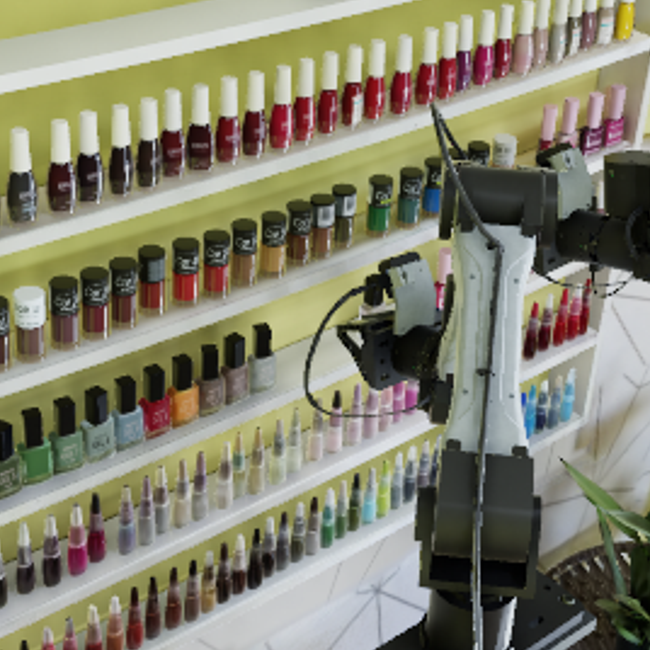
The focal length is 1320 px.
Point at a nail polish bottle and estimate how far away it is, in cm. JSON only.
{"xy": [503, 40], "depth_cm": 145.8}
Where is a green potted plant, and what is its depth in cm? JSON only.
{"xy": [643, 624], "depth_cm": 186.7}
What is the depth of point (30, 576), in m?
1.337
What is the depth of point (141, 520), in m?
1.404
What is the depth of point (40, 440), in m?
1.266
